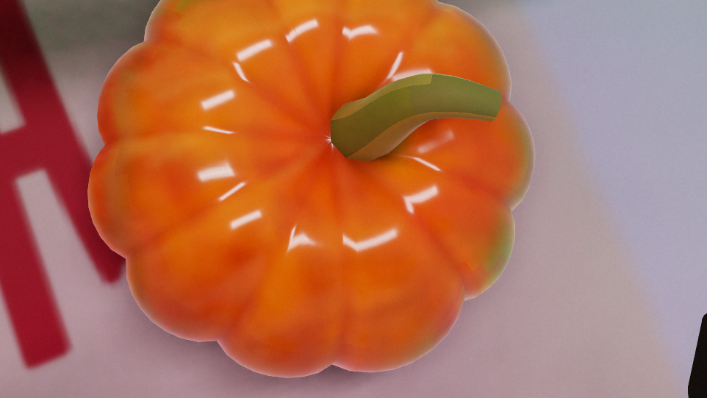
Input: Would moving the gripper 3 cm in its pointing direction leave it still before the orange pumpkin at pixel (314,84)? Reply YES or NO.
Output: YES
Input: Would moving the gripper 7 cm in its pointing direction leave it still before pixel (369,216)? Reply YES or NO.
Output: NO
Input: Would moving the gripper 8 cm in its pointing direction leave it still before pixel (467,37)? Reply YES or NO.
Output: NO
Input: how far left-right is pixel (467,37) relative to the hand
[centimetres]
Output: 2.9 cm to the right
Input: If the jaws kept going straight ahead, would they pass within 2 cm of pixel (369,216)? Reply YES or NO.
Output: YES
